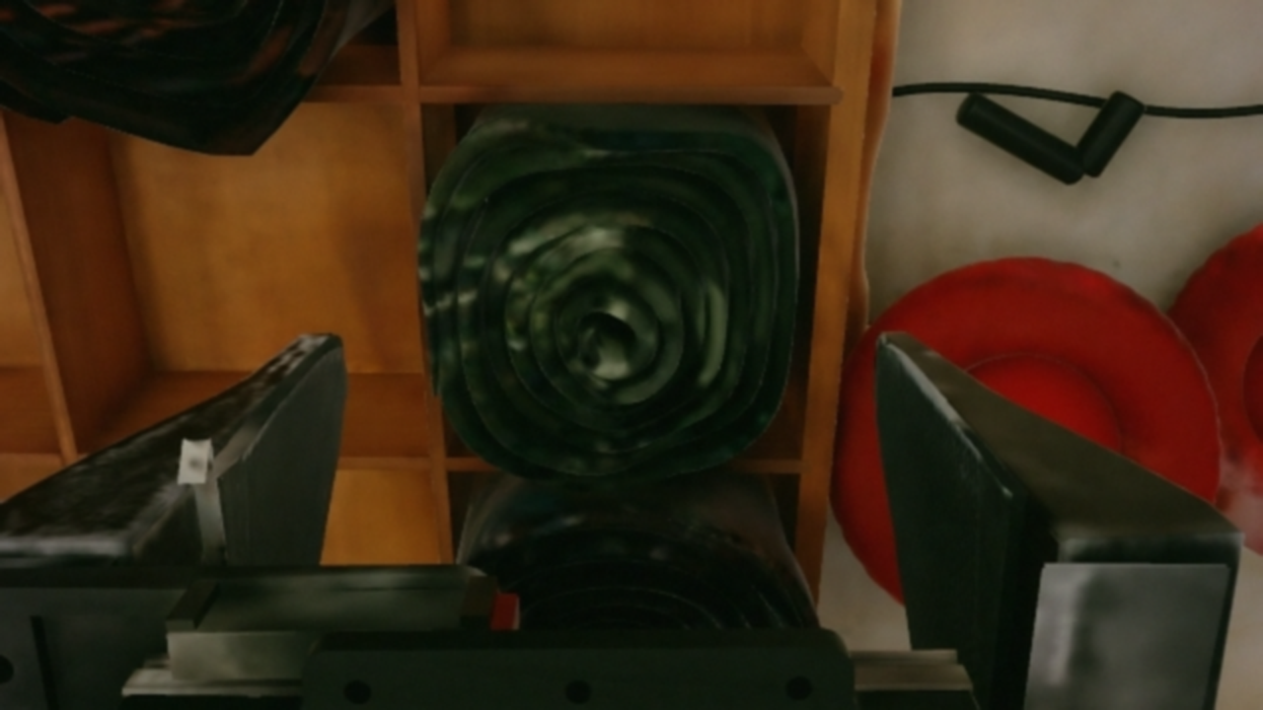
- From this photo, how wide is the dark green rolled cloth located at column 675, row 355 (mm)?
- Probably around 75 millimeters.
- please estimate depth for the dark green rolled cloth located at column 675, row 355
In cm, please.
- Somewhere near 22.7 centimeters.
